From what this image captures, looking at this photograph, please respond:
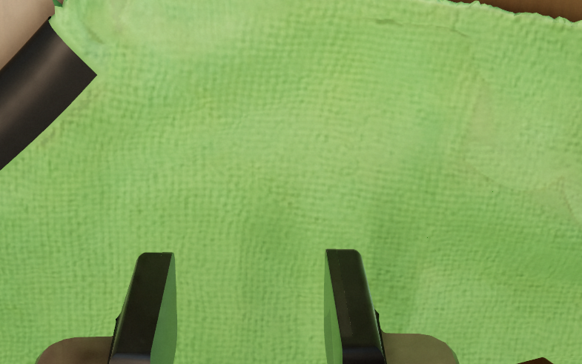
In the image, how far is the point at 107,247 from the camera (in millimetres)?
224

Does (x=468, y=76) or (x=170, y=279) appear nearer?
(x=170, y=279)

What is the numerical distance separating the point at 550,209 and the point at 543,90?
0.033 m

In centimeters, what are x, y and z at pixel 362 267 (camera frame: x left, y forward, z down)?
(-1.3, 15.0, 1.6)

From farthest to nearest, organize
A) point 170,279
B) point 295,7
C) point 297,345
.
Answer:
point 297,345, point 295,7, point 170,279

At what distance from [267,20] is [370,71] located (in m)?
0.030

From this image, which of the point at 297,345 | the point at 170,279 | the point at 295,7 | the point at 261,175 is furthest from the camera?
the point at 297,345

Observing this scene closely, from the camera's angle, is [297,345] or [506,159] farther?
[297,345]

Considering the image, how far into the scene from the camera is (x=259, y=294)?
0.233 m

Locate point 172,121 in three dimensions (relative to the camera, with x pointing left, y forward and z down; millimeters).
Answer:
(31, 208, -16)

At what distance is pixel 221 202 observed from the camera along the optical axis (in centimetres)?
22.1

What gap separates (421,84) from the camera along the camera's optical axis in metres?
0.210

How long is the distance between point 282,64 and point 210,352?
0.297 feet

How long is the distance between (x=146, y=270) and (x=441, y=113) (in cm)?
9.8

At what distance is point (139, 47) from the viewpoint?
199mm

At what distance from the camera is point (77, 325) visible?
233 millimetres

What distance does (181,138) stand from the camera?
21.1cm

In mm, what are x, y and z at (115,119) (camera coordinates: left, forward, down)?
(45, 205, -16)

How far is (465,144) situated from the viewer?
0.213m

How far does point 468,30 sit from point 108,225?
10.9 cm

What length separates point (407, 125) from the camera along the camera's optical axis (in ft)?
0.699

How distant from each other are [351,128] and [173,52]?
0.051 meters

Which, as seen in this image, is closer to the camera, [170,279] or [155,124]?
[170,279]
